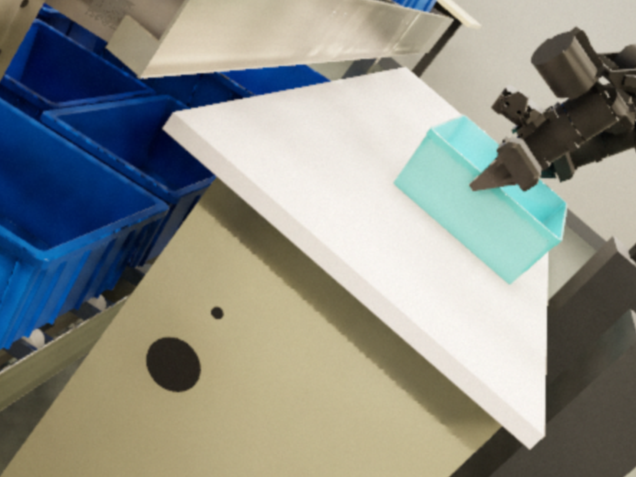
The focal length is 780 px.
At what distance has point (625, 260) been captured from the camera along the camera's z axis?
1.546 metres

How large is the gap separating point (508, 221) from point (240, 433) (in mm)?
445

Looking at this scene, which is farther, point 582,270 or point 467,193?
point 582,270

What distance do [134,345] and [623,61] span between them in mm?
675

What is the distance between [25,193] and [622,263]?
112.1 cm

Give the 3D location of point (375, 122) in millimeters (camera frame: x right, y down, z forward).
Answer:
(97, -193, 1305)

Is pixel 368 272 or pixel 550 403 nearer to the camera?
pixel 368 272

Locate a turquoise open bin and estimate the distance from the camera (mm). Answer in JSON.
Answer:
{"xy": [508, 220], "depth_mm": 1030}

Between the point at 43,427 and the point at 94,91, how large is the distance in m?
0.779

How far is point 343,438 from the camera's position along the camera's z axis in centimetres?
86.0

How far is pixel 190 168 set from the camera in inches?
60.12

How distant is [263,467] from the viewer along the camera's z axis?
35.38 inches

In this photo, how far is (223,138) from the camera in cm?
80.9

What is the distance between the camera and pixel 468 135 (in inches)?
51.81

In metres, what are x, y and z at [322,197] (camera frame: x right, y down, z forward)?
(0.005, -0.045, 0.860)

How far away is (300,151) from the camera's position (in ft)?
3.073

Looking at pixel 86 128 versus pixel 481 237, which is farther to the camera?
pixel 86 128

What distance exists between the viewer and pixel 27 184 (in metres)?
1.125
